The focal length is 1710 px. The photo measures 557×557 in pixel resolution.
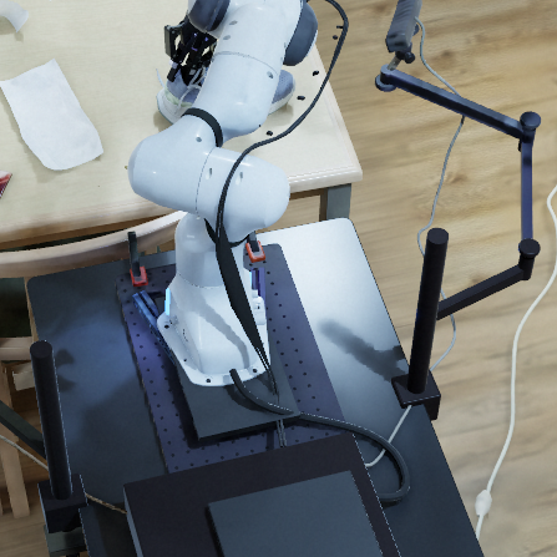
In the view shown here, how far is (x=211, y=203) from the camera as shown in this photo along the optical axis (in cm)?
260.4

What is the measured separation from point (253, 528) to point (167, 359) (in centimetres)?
42.5

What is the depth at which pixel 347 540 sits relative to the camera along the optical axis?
256.0 cm

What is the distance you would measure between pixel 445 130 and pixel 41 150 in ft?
4.762

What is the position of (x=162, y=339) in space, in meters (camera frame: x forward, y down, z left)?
(2.883, 0.103, 0.196)

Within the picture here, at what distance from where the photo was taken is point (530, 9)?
475.6 centimetres

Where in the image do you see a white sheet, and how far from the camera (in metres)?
(56, 145), 3.339 metres

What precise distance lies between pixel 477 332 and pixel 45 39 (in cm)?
124.1

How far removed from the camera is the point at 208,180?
259.5cm

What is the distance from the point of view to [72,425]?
9.218 feet

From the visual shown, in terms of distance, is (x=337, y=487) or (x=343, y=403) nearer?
(x=337, y=487)

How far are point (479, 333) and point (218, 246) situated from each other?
151.1 centimetres

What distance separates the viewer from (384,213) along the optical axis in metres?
4.268

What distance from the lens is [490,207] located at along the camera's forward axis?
168.80 inches

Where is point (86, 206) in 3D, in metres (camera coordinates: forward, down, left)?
(3.240, -0.138, 0.365)

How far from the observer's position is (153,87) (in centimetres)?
344.7
